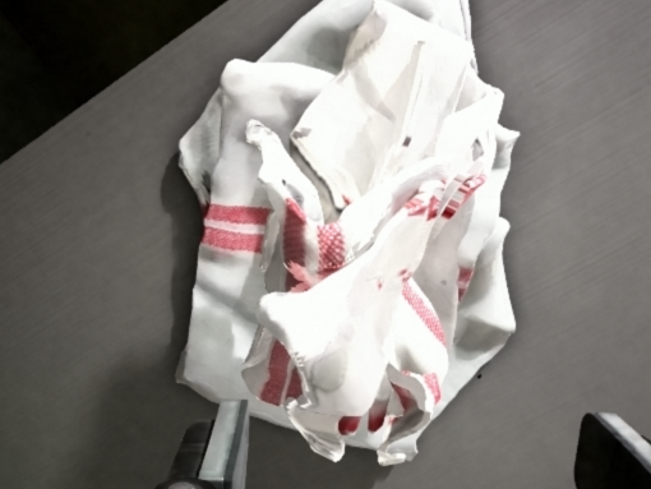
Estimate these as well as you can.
[request] Vertically, in the tool's frame, how far is it from the tool tip's line to the crumpled white towel at <323, 253>?
[A] up by 3.2 cm
[B] down by 3.2 cm
[reply] A
[request] State the distance between the gripper fingertips and point <172, 188>.
[A] 9.0 cm
[B] 19.8 cm
[reply] B
[request] fingertips to point <87, 305> under 18 cm?
[A] Yes
[B] No
[reply] B
[request] Looking at the image, does the crumpled white towel at <323, 253> sit to the right of the end effector?
[A] No
[B] Yes
[reply] A
